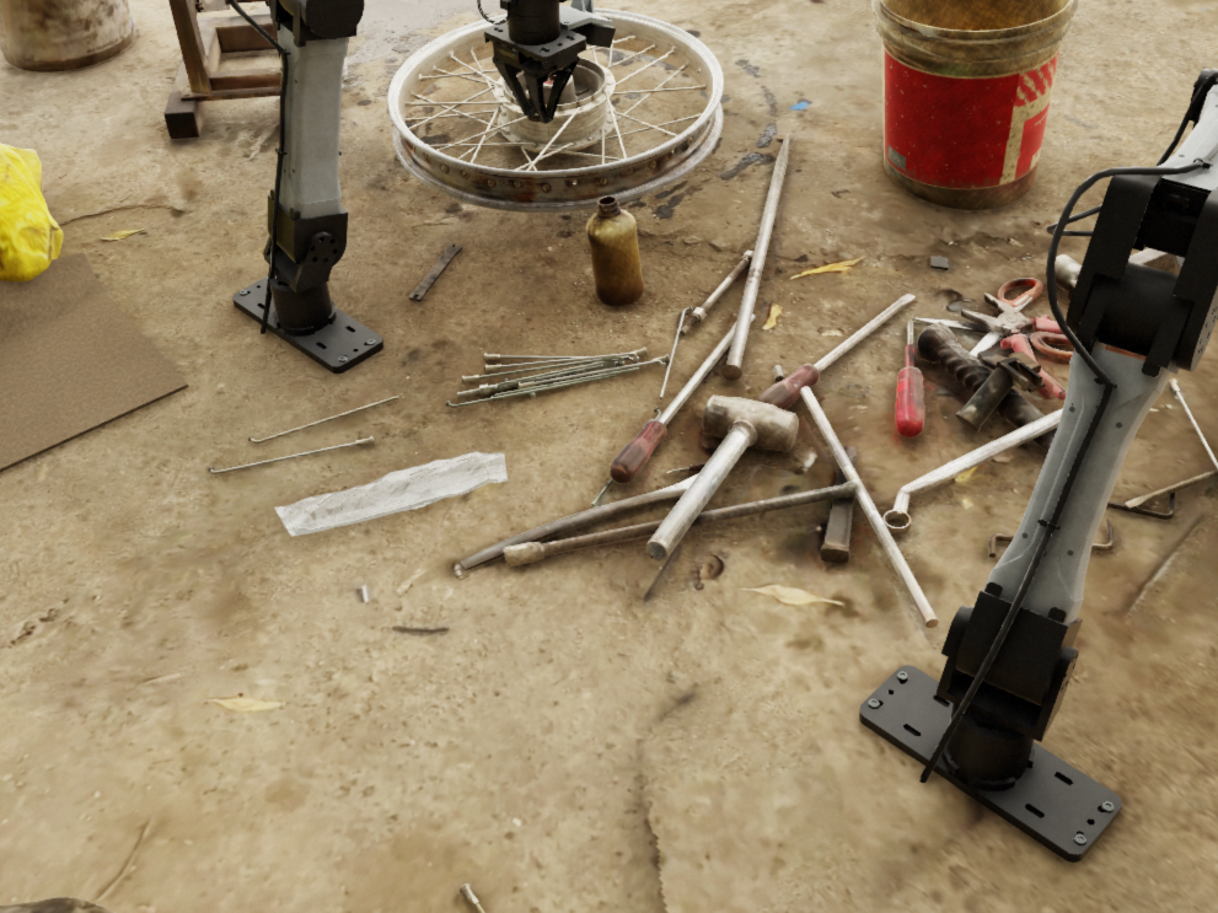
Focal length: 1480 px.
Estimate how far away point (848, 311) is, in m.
1.62
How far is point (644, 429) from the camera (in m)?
1.46
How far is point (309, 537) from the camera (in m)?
1.40
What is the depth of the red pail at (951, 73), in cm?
166.0
